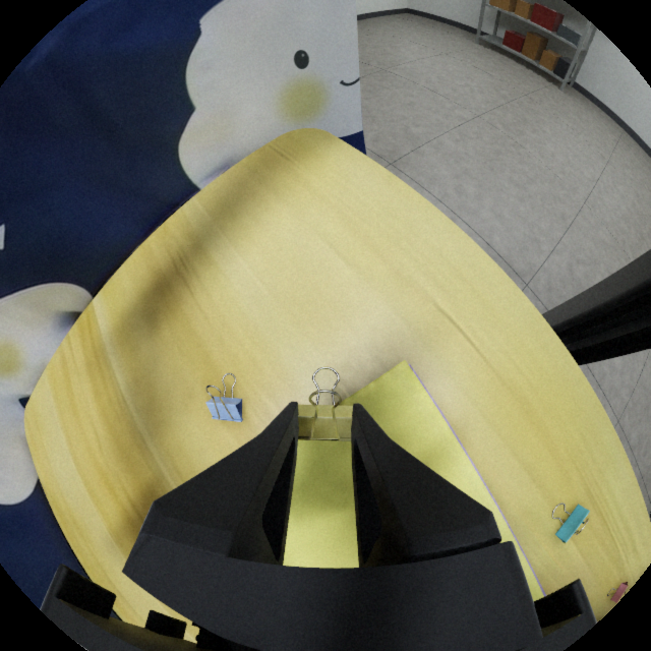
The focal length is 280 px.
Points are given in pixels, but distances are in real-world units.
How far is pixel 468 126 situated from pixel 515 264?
0.900m

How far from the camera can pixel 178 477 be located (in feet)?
0.604

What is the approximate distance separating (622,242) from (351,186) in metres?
1.775

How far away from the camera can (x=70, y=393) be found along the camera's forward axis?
0.722 ft

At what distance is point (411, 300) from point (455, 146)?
1405mm

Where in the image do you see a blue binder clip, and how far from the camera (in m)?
(226,407), 0.180 m

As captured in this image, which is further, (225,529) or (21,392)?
(21,392)

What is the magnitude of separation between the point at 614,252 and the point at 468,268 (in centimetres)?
159.4

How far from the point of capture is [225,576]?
2.9 centimetres

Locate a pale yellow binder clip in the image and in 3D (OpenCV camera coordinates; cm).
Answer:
(330, 426), at (0.2, 4.3, 11.4)

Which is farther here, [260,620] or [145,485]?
[145,485]

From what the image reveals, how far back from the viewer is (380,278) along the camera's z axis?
20.2cm

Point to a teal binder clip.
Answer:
(567, 527)

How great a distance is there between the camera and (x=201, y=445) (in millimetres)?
189

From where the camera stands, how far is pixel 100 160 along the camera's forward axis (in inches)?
5.75

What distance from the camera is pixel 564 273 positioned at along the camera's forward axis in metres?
0.881

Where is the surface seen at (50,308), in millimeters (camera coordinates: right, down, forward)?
(-303, -18, 199)

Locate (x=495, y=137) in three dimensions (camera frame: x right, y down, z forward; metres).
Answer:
(0.953, -1.050, 1.098)

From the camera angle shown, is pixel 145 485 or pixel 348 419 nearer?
pixel 348 419

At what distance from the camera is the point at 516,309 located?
0.594 ft
